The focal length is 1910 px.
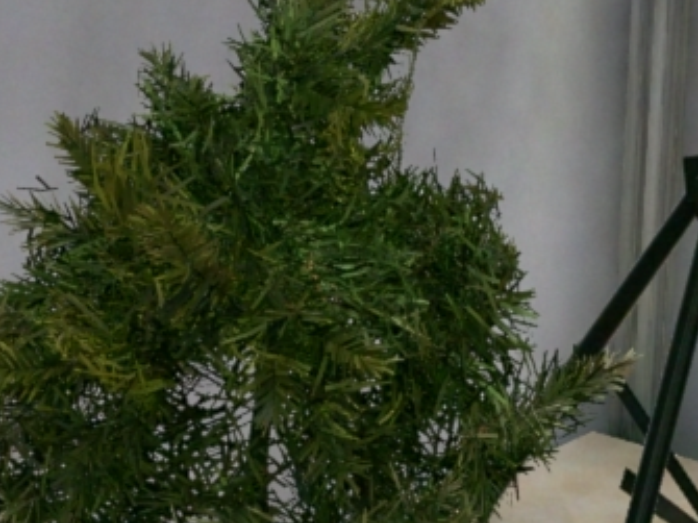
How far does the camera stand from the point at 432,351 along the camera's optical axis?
1.937 feet

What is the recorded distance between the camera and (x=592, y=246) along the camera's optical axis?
1.31 m

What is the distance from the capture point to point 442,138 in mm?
1159

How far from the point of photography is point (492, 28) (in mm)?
1176

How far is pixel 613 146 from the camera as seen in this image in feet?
4.28

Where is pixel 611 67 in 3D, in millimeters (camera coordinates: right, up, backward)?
(178, 132, -1285)

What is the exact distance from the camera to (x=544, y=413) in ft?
2.00

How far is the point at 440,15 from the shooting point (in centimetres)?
64.9

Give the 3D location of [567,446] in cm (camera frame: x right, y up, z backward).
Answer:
(15.0, -12.7, -130.2)

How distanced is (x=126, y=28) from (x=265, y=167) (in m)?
0.33

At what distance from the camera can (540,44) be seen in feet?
4.00

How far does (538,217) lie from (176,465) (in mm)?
677

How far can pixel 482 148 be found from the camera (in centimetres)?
119.1

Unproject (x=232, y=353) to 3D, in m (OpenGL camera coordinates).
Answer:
(-0.035, -0.028, -0.580)

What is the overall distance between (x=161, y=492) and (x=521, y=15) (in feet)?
2.17
